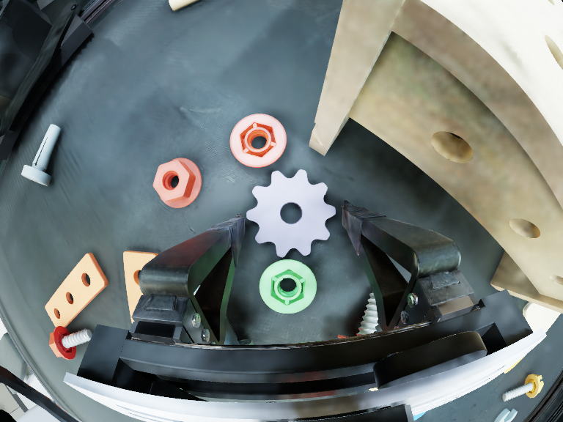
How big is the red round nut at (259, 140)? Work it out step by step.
Real span ~ 3.4 cm
Endpoints: (230, 140), (286, 140)
Span in the image = 286 - 230 = 56 px
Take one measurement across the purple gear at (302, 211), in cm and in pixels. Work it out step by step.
Real span ~ 5.4 cm
Endpoints: (246, 215), (335, 210)
Span in the image = sqrt((335 - 246)**2 + (215 - 210)**2) = 89 px
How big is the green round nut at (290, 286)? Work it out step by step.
Real span ~ 3.4 cm
Endpoints: (259, 286), (316, 286)
Span in the image = 316 - 259 = 57 px
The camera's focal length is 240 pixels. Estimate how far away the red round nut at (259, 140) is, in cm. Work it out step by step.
Distance = focal length * real span / span in the image = 240 * 3.4 / 56 = 14.6 cm
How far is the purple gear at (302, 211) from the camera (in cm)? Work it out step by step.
Distance = focal length * real span / span in the image = 240 * 5.4 / 89 = 14.6 cm
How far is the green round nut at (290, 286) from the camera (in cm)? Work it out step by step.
Distance = focal length * real span / span in the image = 240 * 3.4 / 57 = 14.3 cm
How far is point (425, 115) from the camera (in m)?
0.064
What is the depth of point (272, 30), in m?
0.158
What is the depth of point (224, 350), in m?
0.059
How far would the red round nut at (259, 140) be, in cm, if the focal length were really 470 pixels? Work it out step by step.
Distance = focal length * real span / span in the image = 470 * 3.4 / 56 = 28.5 cm
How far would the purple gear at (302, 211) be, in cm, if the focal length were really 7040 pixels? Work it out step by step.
Distance = focal length * real span / span in the image = 7040 * 5.4 / 89 = 427.1 cm
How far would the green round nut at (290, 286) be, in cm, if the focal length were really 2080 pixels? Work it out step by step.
Distance = focal length * real span / span in the image = 2080 * 3.4 / 57 = 124.1 cm
